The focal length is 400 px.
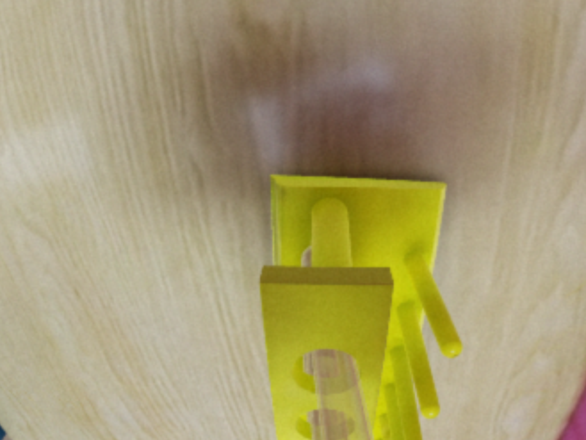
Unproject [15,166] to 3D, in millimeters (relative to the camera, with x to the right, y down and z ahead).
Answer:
(-166, -31, 198)

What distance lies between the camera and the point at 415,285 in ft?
0.554

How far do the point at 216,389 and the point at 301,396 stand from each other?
0.485 feet

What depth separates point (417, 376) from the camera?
160 millimetres

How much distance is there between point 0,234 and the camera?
0.219 meters

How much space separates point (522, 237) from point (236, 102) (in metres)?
0.167

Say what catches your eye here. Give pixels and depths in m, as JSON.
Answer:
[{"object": "yellow test tube rack", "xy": [382, 271], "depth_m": 0.116}]

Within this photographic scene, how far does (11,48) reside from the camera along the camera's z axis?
16.9cm

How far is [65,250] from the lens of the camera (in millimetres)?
219

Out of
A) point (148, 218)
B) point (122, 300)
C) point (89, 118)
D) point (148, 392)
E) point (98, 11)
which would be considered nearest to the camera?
point (98, 11)

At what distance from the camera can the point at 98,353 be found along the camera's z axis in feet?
0.835

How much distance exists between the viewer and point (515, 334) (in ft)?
0.735

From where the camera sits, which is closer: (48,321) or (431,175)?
(431,175)

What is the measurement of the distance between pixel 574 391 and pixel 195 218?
0.316m

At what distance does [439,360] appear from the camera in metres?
0.235

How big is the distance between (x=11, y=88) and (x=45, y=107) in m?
0.028

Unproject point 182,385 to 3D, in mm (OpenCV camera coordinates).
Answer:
(-80, 116, 260)

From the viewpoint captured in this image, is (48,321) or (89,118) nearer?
(89,118)
